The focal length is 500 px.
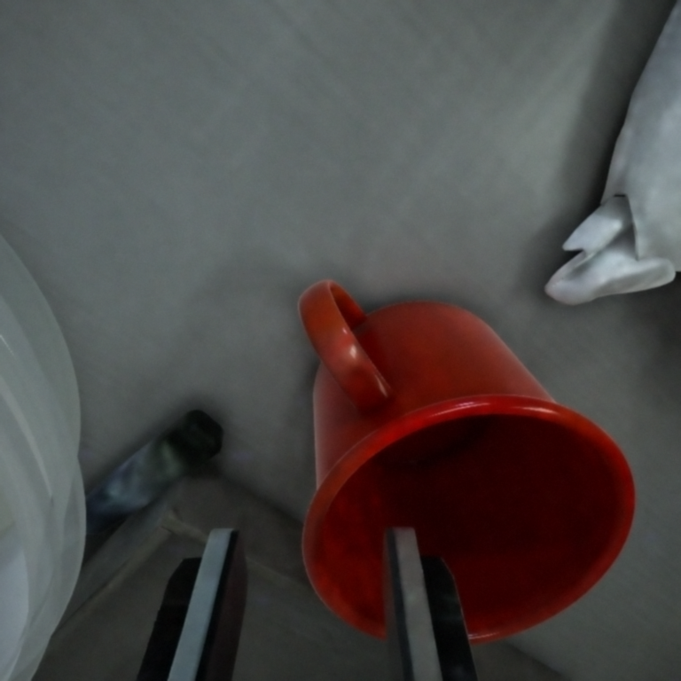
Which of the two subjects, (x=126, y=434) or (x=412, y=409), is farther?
(x=126, y=434)

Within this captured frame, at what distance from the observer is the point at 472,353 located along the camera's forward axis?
0.148 metres

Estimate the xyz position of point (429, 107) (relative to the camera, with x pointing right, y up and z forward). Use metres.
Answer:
(0.029, 0.075, 0.162)

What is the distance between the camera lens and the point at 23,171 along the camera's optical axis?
0.161 m

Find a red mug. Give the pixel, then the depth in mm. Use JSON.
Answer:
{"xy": [454, 448], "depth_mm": 220}

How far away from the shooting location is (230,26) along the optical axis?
148 millimetres

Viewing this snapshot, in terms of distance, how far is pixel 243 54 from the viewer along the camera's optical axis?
151 millimetres

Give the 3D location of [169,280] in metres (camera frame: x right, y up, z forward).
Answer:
(-0.061, 0.022, 0.180)

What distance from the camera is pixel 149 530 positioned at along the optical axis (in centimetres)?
18.8

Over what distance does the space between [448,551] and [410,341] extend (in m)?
0.081

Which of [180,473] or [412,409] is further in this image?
[180,473]

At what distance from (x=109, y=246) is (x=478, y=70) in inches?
5.32

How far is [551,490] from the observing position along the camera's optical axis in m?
0.168

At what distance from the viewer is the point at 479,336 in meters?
0.163

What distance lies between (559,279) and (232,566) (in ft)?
0.466

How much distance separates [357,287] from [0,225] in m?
0.123

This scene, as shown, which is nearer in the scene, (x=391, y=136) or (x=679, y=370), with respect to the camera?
(x=391, y=136)

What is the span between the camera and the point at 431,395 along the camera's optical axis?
0.128 metres
